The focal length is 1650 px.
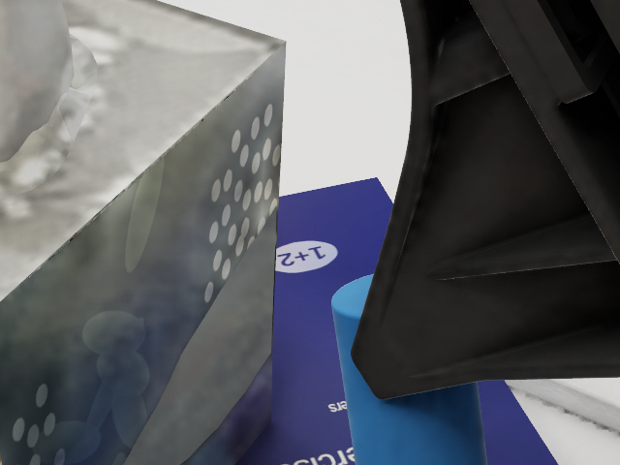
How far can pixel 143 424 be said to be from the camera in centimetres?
38.9

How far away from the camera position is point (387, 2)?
2.389 ft

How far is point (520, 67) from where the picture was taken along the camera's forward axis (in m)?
0.26

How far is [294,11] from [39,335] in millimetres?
413

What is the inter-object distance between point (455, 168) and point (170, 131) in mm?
82

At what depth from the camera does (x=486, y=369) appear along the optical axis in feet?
1.03

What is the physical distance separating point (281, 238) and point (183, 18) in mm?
146

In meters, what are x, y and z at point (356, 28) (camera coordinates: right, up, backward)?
(0.020, 0.088, -0.711)

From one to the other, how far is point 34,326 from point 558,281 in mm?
103

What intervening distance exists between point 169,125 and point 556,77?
0.12 meters

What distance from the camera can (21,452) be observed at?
339 millimetres

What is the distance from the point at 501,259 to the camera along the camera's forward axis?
11.69 inches

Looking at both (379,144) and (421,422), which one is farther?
(379,144)

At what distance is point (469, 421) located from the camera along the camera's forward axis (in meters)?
0.35

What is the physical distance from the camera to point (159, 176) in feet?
1.15

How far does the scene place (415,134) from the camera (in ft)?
0.94

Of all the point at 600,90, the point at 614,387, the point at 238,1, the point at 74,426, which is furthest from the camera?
the point at 238,1

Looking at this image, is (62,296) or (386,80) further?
(386,80)

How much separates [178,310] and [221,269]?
2.0cm

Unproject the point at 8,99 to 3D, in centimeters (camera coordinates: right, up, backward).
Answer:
(-6.2, 2.7, -33.7)

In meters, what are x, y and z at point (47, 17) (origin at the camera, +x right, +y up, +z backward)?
(-0.055, 0.045, -0.347)

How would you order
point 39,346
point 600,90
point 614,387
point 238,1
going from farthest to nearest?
point 238,1 → point 614,387 → point 39,346 → point 600,90

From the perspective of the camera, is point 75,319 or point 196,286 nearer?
point 75,319
